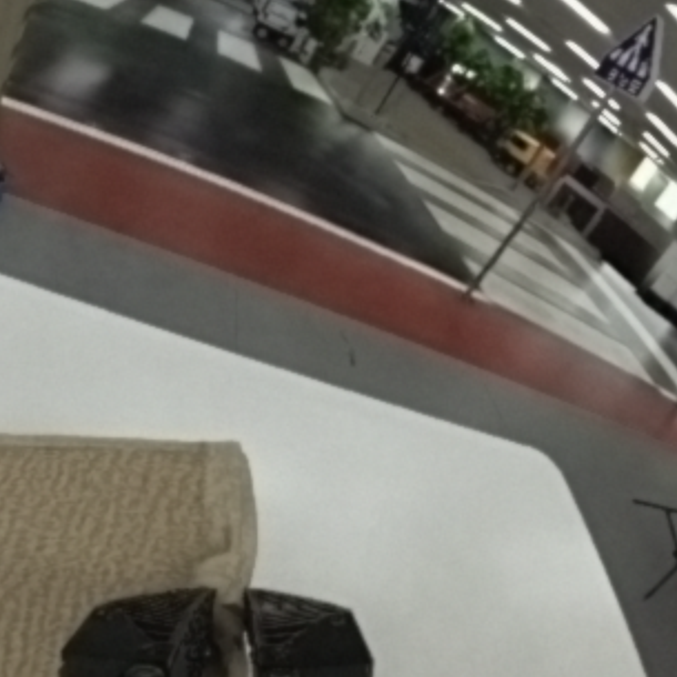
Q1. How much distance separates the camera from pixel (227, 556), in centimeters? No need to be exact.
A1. Depth: 19 cm.

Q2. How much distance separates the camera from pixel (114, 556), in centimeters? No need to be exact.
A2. Depth: 19 cm.

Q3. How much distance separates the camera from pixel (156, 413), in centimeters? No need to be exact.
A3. Depth: 37 cm.

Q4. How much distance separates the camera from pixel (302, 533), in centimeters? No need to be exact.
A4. Depth: 36 cm.

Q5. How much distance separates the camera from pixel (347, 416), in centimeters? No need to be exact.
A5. Depth: 48 cm.

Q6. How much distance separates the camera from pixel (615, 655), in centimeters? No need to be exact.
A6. Depth: 43 cm.

